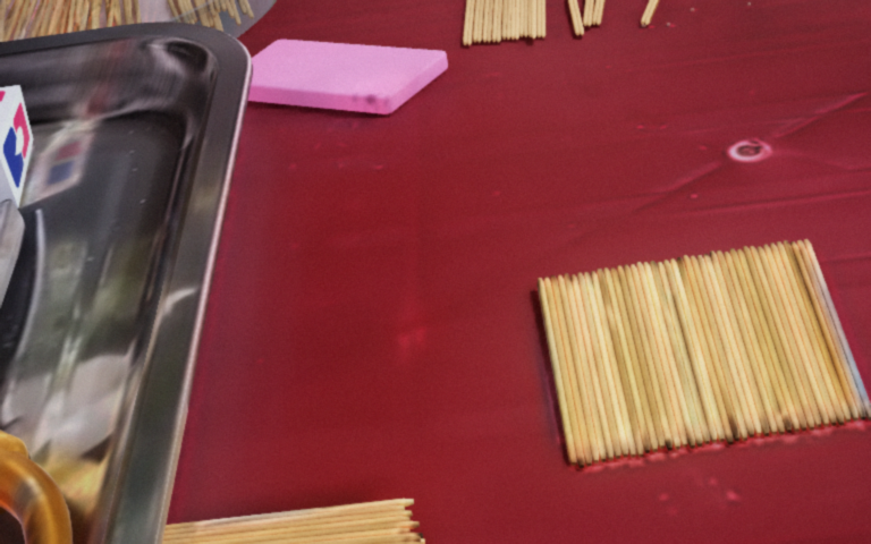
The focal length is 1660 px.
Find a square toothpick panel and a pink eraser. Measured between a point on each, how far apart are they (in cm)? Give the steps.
Square toothpick panel: pixel (744, 364), depth ≈ 36.2 cm
Pink eraser: pixel (375, 78), depth ≈ 49.0 cm
Gap in the image plane ≈ 11.5 cm
Depth gap = 49.0 - 36.2 = 12.8 cm
Straight-line distance = sqrt(gap in the image plane^2 + depth gap^2) = sqrt(11.5^2 + 12.8^2) = 17.2 cm
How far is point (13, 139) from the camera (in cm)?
46.4
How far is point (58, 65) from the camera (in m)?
0.500
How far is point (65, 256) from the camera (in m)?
0.438
